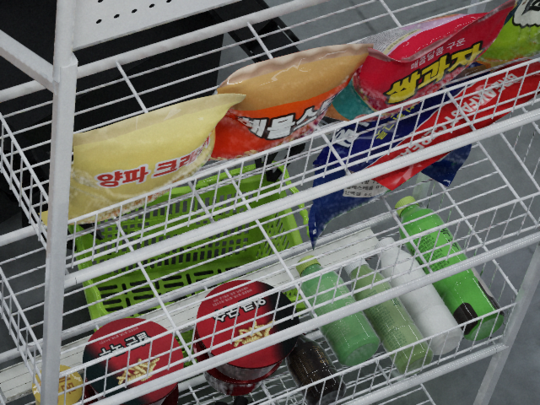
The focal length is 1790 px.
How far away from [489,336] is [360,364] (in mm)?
218

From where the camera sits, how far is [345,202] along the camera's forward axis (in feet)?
6.878

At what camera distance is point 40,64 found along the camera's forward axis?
1.569 meters

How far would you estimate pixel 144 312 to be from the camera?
2.859 m

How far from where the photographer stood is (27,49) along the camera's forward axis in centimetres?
161.6

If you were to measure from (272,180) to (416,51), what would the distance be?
1030mm

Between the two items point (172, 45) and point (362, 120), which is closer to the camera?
point (362, 120)

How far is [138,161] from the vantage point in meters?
1.675

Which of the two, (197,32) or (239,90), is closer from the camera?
(239,90)

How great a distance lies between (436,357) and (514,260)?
250 millimetres

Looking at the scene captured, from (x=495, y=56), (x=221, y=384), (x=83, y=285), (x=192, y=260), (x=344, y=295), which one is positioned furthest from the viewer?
(x=192, y=260)

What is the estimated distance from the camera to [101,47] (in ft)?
9.380

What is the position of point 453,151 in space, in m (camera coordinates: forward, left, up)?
(2.211, -0.227, 0.063)

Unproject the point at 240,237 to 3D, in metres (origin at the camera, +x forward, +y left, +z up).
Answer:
(2.898, 0.049, -0.057)

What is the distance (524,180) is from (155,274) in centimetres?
68.5

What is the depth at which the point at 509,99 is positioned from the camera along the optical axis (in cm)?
199.9

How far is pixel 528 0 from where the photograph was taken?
1.925 m
